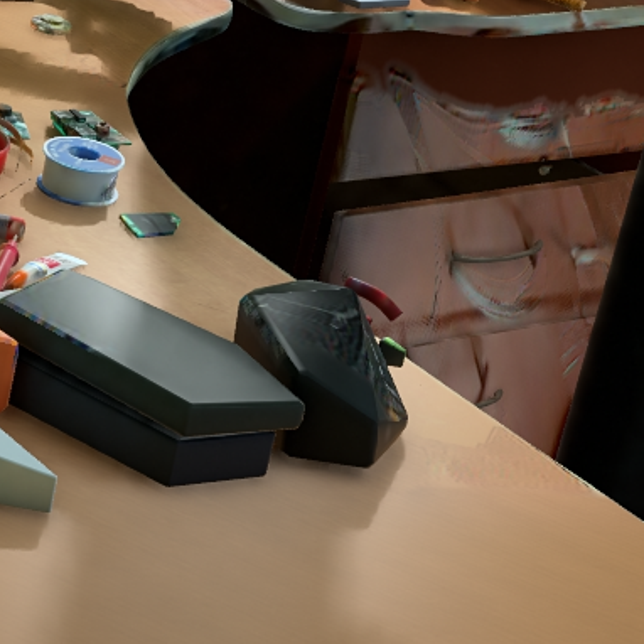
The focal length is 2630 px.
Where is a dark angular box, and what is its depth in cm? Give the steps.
Position in the image: (211, 378)
Edge pixels: (25, 286), (278, 429)
Size in the image = sqrt((278 - 25)^2 + (429 - 286)^2) = 291 px
Actual size ≈ 16.3 cm
Depth = focal length * actual size / size in the image = 2630 * 16.3 / 291 = 147.3 cm
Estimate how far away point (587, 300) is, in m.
2.528
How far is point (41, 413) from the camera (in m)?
1.410
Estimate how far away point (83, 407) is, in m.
1.392
